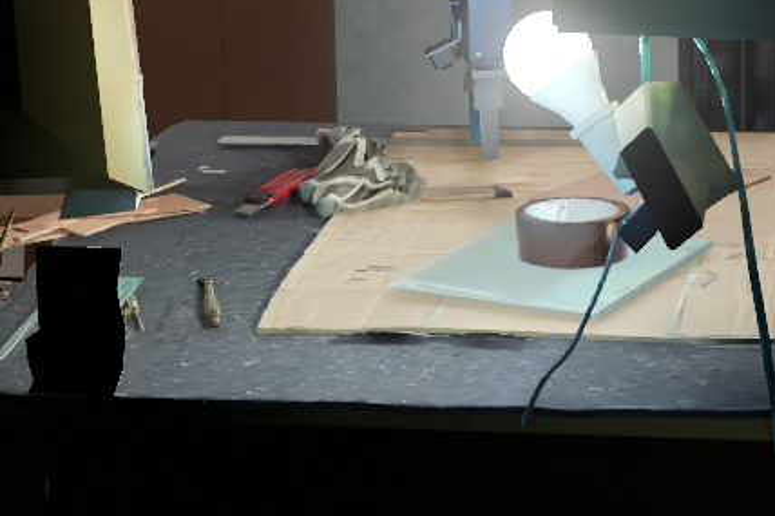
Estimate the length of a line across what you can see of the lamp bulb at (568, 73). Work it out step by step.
True span: about 9.2 cm
Opposite edges: (509, 34), (608, 99)
Span in the image = sqrt((608 - 509)^2 + (99 - 34)^2) = 118 px
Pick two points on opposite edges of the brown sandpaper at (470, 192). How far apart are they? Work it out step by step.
True span: about 8.7 cm
Opposite edges: (420, 195), (510, 191)
Span in the image = sqrt((510 - 420)^2 + (195 - 191)^2) = 90 px
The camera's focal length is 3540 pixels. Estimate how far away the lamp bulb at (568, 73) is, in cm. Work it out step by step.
Depth = focal length * true span / span in the image = 3540 * 9.2 / 118 = 276.0 cm
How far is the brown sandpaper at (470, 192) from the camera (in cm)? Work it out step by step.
Depth = focal length * true span / span in the image = 3540 * 8.7 / 90 = 342.2 cm
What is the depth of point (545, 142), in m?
3.626
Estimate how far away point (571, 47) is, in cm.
274.2
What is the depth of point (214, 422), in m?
2.866
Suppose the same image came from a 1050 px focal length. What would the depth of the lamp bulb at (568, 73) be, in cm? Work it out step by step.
Depth = focal length * true span / span in the image = 1050 * 9.2 / 118 = 81.9 cm
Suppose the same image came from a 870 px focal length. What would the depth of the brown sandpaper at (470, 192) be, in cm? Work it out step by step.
Depth = focal length * true span / span in the image = 870 * 8.7 / 90 = 84.1 cm
